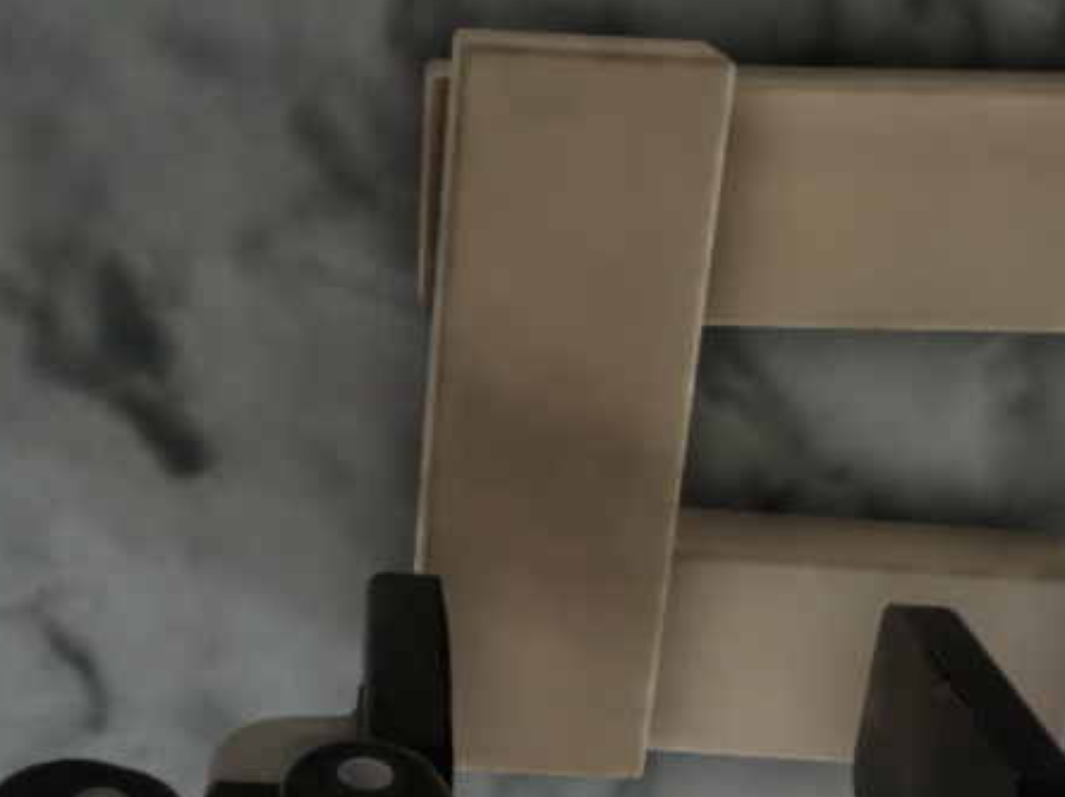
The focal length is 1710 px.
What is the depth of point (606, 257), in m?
0.162
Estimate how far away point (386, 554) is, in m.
0.206
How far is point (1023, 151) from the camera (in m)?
0.173
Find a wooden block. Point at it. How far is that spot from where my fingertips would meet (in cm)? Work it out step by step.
Where the fingertips would meet: at (648, 676), depth ≈ 17.1 cm
Wooden block: at (587, 283), depth ≈ 16.2 cm
Forward = object depth - fingertip depth = 16.2 - 17.1 = -0.9 cm
Right of the fingertips ≈ -0.7 cm
Down from the fingertips ≈ -3.8 cm
Distance = √(forward² + right² + down²) = √((-0.9)² + (-0.7)² + (-3.8)²) = 4.0 cm
